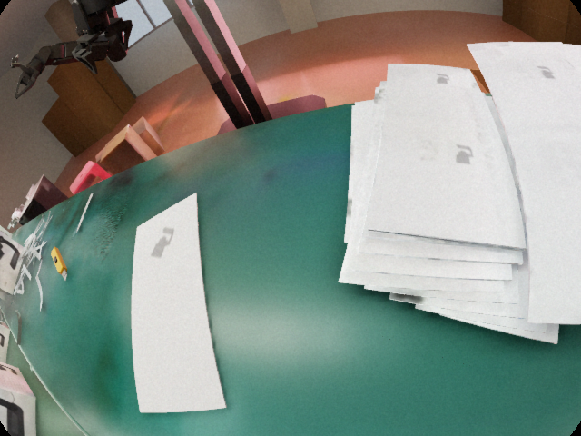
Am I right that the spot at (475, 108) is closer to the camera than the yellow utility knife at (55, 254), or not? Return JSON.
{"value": true}

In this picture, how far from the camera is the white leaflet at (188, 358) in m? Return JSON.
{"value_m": 0.130}

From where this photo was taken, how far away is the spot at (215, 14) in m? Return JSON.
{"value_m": 0.599}

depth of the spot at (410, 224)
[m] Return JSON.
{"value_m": 0.101}

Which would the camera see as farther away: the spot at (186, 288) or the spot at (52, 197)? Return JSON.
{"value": "spot at (52, 197)"}

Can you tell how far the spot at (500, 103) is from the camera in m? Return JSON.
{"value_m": 0.087}

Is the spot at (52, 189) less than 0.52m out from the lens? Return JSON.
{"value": false}

